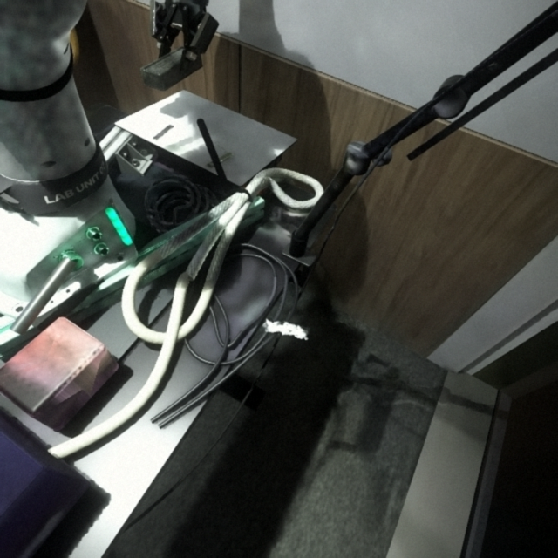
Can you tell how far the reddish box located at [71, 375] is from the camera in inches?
14.8 inches or so.
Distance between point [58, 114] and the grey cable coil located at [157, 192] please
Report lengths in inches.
Roughly 11.2 inches.
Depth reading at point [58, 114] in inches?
It's roughly 13.7 inches from the lens.
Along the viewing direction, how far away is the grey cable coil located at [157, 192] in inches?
24.9 inches or so.
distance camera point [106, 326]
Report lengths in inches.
19.1 inches, roughly.
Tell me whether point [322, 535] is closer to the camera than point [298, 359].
Yes.
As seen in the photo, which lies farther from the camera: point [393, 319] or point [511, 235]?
Point [393, 319] is the farther one.
